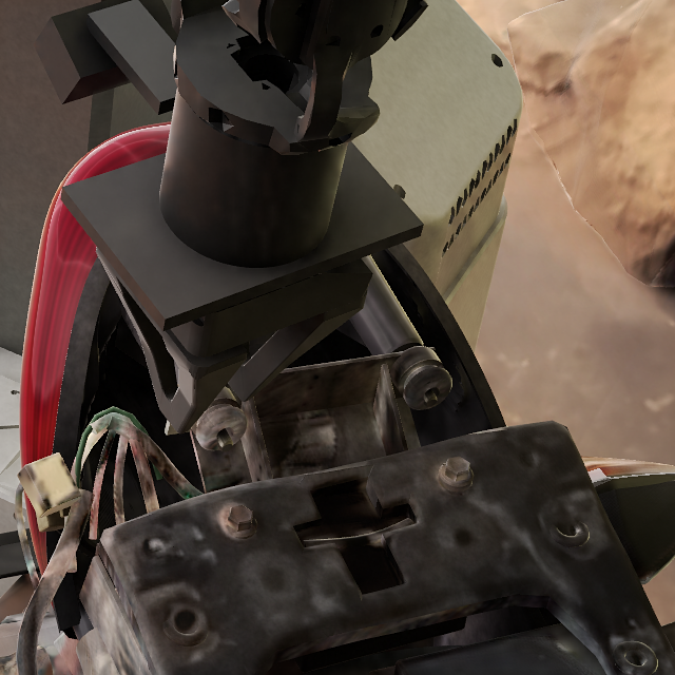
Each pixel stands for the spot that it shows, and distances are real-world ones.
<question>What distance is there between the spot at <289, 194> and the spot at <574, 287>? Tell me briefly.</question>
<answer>Somewhere around 153.8 centimetres.</answer>
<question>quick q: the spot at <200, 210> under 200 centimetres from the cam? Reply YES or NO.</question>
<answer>YES</answer>
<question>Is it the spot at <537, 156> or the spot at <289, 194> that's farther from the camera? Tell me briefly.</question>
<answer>I'd go with the spot at <537, 156>.</answer>
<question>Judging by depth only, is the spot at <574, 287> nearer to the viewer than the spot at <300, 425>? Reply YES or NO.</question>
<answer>NO</answer>
